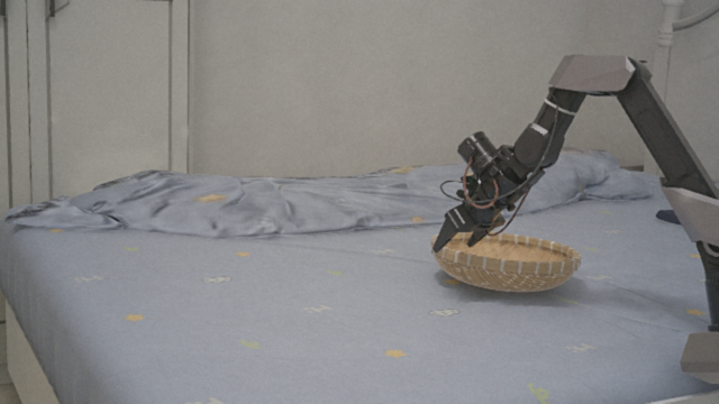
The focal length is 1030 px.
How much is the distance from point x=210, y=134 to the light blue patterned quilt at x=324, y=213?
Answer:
Roughly 1.02 m.
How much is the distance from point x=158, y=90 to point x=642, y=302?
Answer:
Roughly 1.37 m.
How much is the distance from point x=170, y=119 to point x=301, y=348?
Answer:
Roughly 1.26 m.
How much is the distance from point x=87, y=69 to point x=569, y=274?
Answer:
Roughly 1.34 m.
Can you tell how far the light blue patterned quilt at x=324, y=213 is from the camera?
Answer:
Roughly 2.35 m.
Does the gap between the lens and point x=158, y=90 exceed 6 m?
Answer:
No
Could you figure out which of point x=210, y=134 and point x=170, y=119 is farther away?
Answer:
Point x=210, y=134 is farther.
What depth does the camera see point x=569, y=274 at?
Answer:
1.89 m, roughly.
